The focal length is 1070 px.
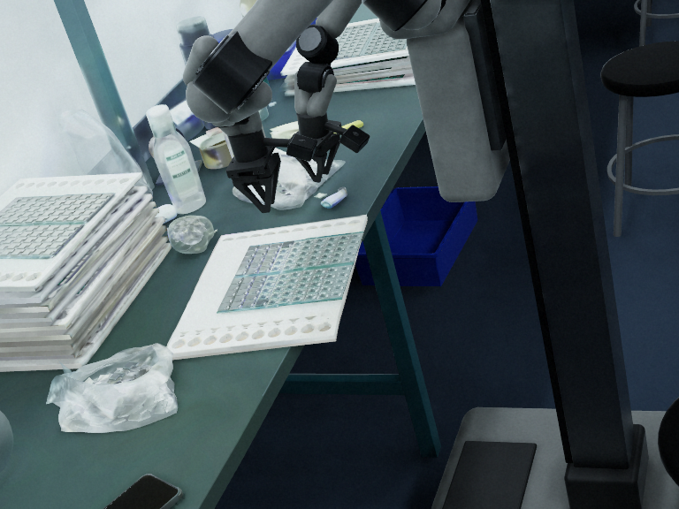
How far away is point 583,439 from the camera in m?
1.89

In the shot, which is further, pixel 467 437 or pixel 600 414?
pixel 467 437

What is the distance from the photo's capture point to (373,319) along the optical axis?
3.05 meters

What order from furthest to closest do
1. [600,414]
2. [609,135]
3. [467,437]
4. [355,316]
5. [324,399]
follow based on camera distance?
[609,135], [355,316], [324,399], [467,437], [600,414]

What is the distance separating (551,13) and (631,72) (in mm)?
1536

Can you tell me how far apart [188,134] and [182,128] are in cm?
2.1

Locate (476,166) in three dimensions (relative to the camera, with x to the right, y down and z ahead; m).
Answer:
(0.208, -0.134, 1.627)

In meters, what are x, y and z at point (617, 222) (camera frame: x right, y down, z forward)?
(0.806, -0.093, 3.089)

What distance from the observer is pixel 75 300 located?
1786 mm

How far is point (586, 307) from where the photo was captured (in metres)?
1.74

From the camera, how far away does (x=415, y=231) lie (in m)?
3.43

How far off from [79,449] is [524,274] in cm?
176.5

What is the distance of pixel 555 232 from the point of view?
1.68 metres

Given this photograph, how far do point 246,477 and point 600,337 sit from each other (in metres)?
1.13

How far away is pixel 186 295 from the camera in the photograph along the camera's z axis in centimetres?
188.6

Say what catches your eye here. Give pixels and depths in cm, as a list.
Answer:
- white tray (229, 343): 169.2 cm
- white rectangular slab (197, 318): 178.0 cm

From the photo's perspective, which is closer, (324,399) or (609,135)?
(324,399)

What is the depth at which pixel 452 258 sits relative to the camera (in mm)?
3189
